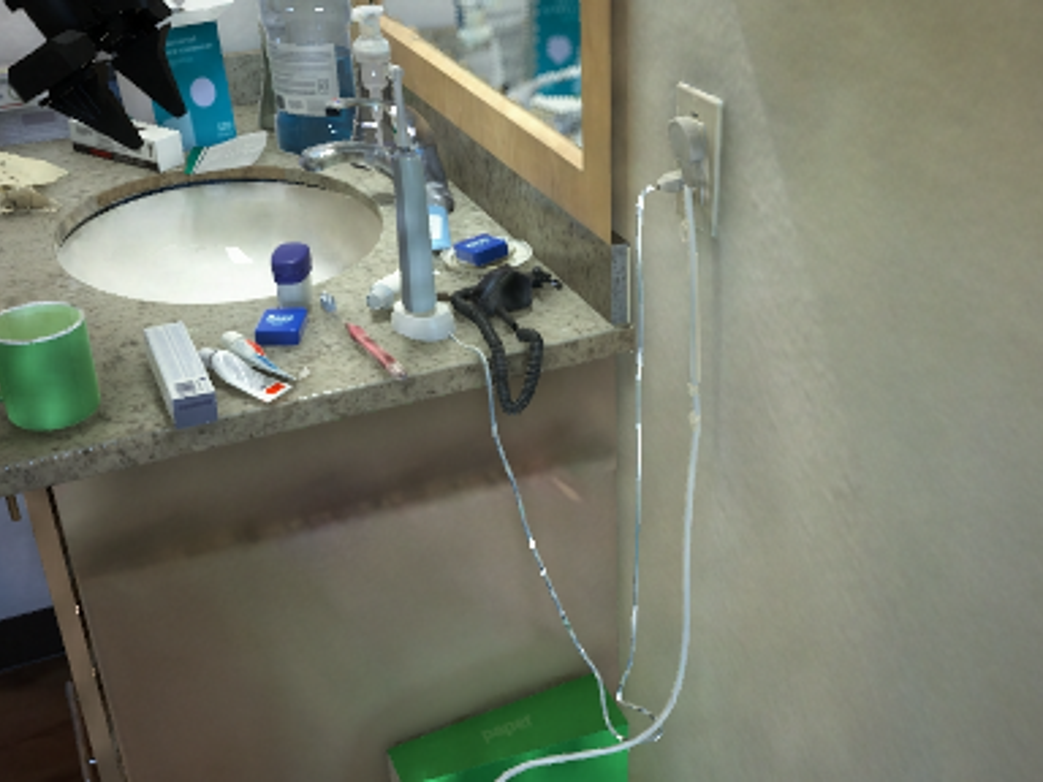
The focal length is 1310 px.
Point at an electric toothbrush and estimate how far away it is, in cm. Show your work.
Position in the image: (411, 264)
Edge pixels: (405, 146), (420, 311)
Span in the image = sqrt((420 - 405)^2 + (311 - 146)^2) = 166 px
True span ≈ 15.5 cm
Depth = focal length * true span / span in the image = 1310 * 15.5 / 166 = 122.3 cm
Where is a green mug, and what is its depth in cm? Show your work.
Position in the image: (36, 373)
Edge pixels: (22, 304), (44, 431)
Span in the image = sqrt((44 - 22)^2 + (431 - 304)^2) = 129 px
True span ≈ 10.9 cm
Depth = focal length * true span / span in the image = 1310 * 10.9 / 129 = 110.7 cm
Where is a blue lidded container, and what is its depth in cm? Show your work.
Position in the image: (291, 275)
Edge pixels: (291, 242), (291, 306)
Span in the image = 306 - 242 = 64 px
True span ≈ 6.3 cm
Depth = focal length * true span / span in the image = 1310 * 6.3 / 64 = 129.0 cm
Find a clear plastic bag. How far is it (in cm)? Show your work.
Position in the image: (199, 158)
Edge pixels: (187, 164), (266, 145)
Span in the image = sqrt((266 - 187)^2 + (164 - 145)^2) = 81 px
True span ≈ 10.0 cm
Depth = focal length * true span / span in the image = 1310 * 10.0 / 81 = 161.7 cm
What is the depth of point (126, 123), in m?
1.056
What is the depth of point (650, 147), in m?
1.148
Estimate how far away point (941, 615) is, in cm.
91.1
